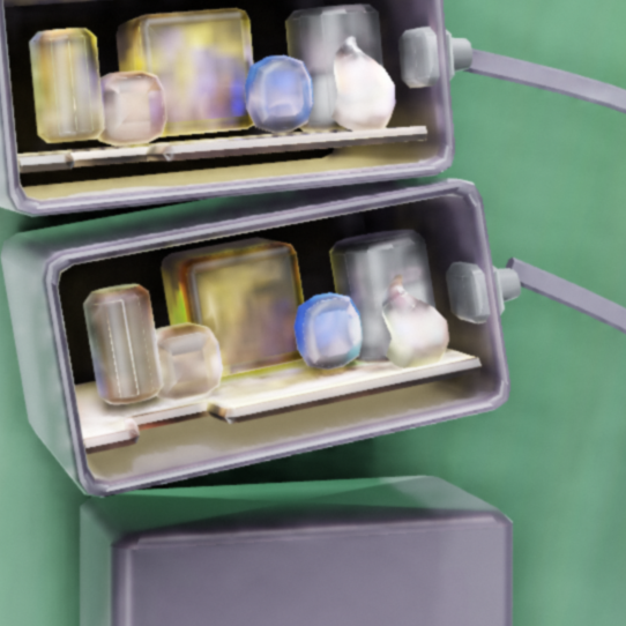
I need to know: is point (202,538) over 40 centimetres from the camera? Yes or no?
No
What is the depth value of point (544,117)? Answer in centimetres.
22.9
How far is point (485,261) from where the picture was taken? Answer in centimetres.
18.4
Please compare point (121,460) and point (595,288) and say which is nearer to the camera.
point (121,460)
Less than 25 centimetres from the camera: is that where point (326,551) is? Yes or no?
Yes
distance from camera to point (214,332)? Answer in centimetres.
19.0
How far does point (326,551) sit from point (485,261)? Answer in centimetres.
4.0
